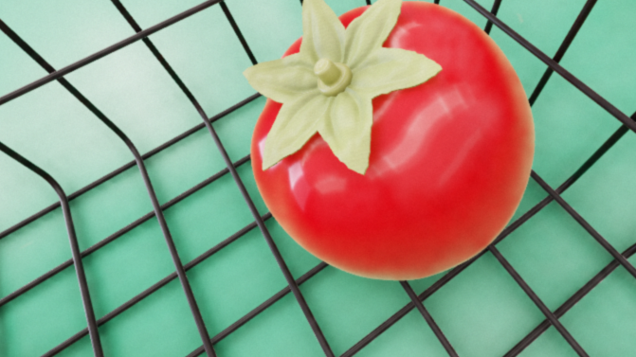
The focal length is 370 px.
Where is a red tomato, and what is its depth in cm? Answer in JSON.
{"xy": [394, 112], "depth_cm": 6.7}
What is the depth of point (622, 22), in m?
0.160
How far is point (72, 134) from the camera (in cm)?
15.3
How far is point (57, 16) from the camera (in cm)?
19.4
